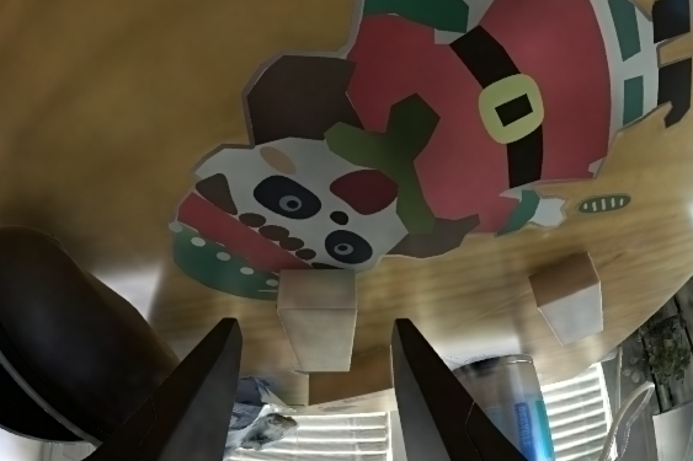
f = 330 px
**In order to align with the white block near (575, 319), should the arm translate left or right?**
Right

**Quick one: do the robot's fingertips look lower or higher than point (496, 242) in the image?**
Lower

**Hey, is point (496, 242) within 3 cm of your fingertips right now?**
No

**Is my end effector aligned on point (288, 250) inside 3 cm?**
Yes

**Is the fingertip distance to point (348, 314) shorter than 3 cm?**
Yes

